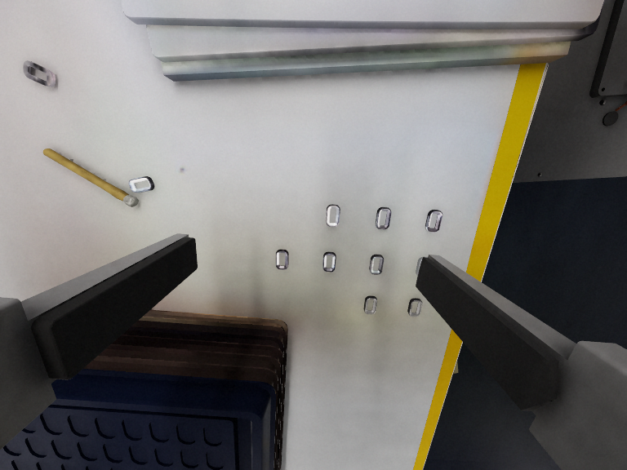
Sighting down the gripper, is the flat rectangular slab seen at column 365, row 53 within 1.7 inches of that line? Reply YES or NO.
NO
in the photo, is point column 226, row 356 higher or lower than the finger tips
lower
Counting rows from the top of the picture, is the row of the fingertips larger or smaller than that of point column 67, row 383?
smaller
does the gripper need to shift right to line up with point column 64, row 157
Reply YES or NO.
NO
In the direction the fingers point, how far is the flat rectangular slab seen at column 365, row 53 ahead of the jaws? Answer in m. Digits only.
0.066
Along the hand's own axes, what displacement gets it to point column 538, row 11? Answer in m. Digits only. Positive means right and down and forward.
0.106, -0.102, 0.054
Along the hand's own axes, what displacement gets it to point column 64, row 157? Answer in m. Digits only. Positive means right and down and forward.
-0.160, -0.040, 0.075
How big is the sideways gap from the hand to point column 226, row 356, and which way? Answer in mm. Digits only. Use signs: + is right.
-55
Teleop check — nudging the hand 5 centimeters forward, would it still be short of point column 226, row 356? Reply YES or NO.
NO
